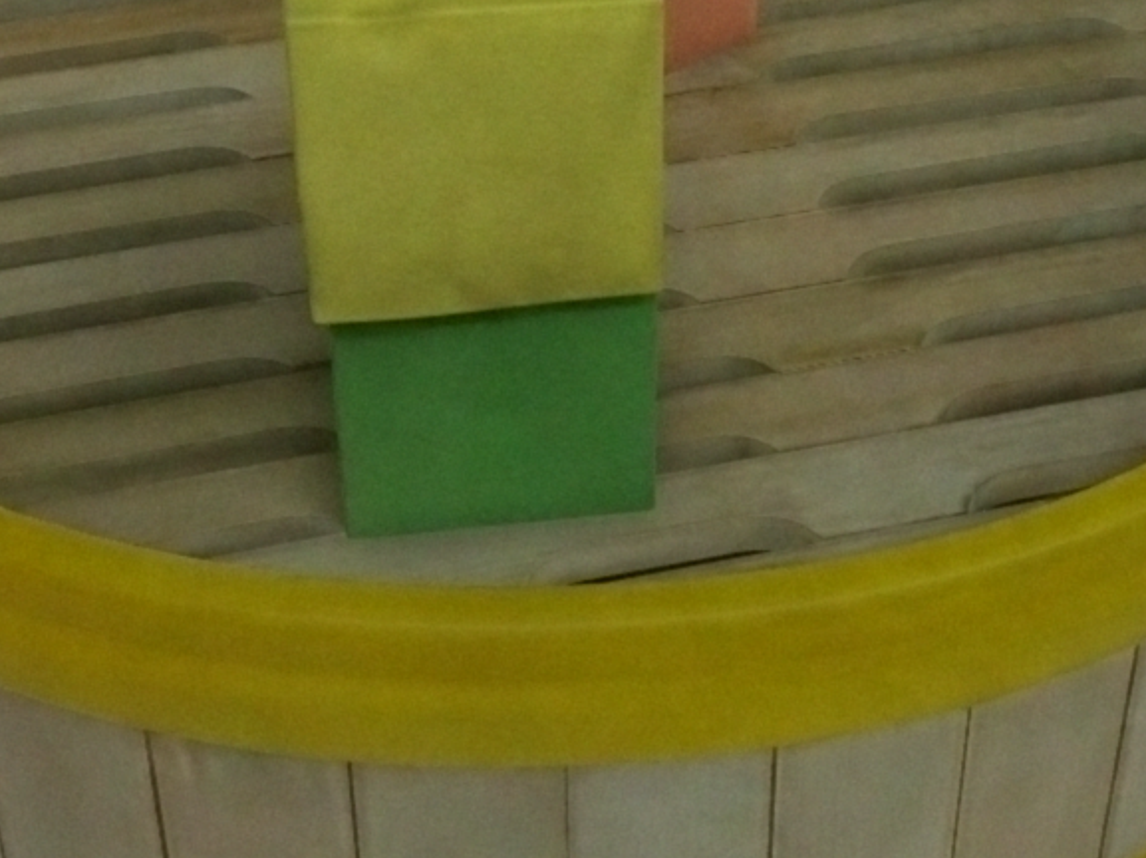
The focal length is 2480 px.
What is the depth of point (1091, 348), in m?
0.291
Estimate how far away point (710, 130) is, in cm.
32.4
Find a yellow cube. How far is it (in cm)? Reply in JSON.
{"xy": [499, 84], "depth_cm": 22.8}
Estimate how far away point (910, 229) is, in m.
0.308
